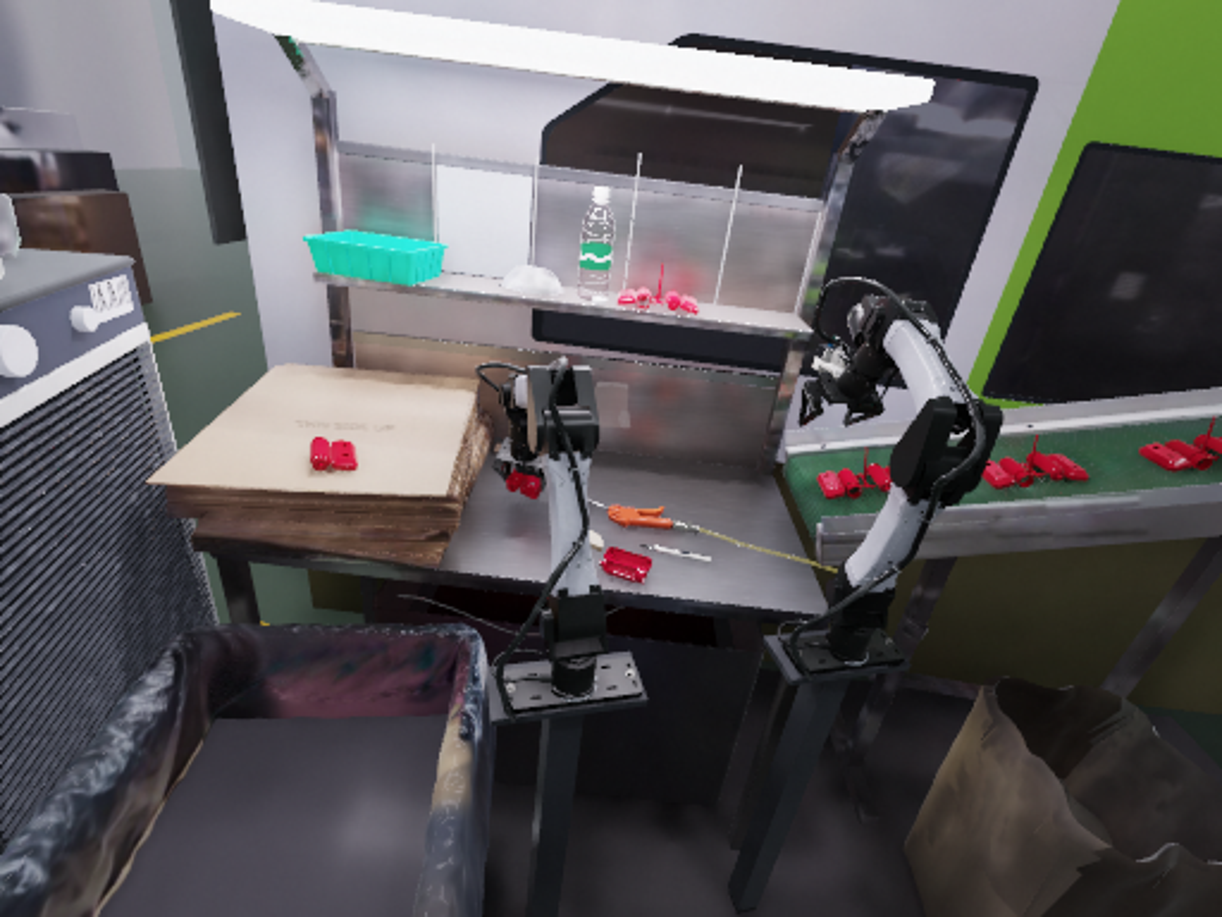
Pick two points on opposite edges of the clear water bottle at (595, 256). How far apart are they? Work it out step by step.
Real size ≈ 20.0 cm
Opposite edges: (592, 298), (600, 198)
Apparent size = √((600 - 592)² + (298 - 198)²) = 100 px
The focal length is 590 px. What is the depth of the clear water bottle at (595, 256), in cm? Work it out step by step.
Distance = focal length · real size / apparent size = 590 · 20.0 / 100 = 118.0 cm
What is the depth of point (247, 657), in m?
1.013
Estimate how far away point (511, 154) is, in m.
1.328
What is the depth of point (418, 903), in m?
0.689
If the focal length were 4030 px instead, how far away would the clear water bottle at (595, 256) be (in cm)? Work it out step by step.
Distance = focal length · real size / apparent size = 4030 · 20.0 / 100 = 806.0 cm
